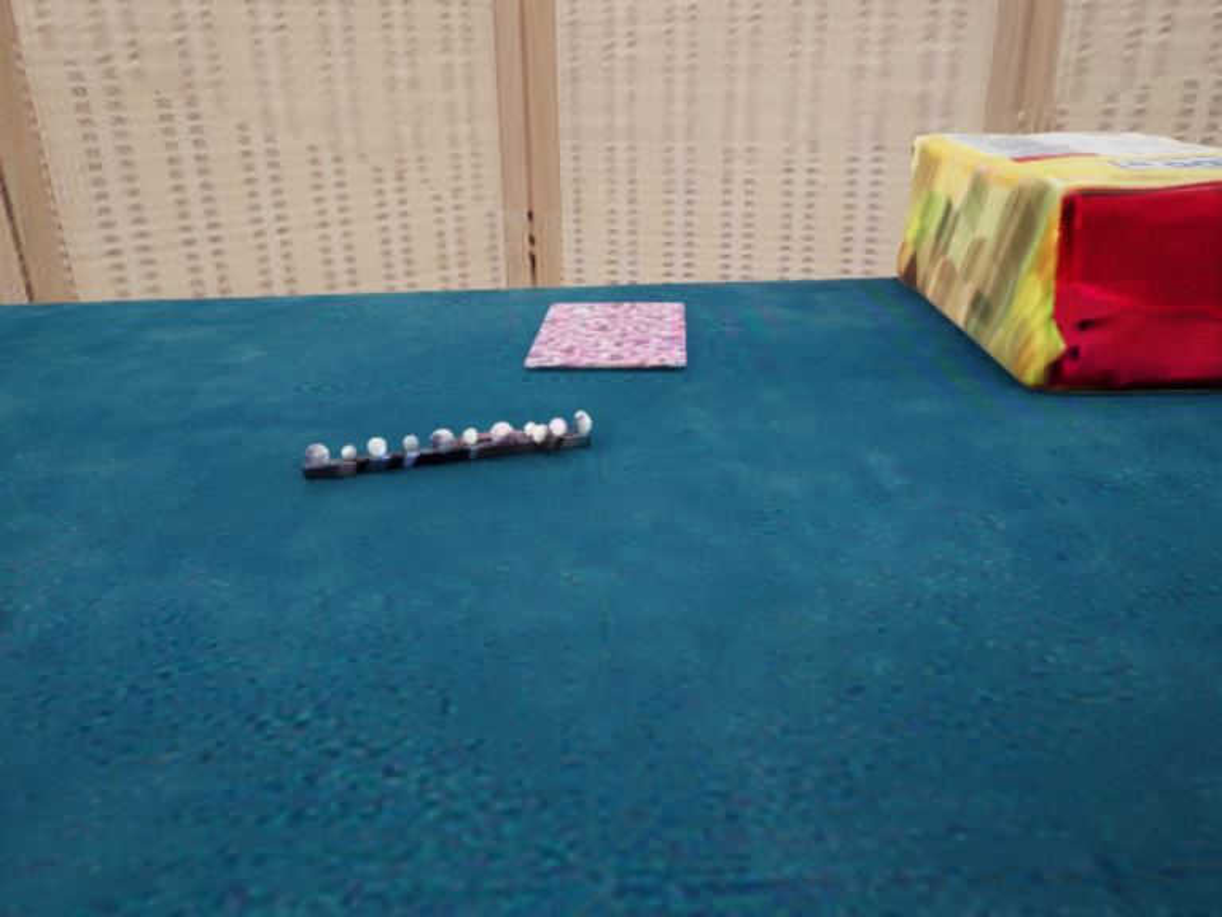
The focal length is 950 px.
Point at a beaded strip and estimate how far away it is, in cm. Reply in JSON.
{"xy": [556, 430], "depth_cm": 26.5}
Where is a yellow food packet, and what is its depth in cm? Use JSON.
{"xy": [1122, 312], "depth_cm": 28.8}
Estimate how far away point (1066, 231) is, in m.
0.281
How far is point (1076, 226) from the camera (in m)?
0.280
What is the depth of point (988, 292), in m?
0.335
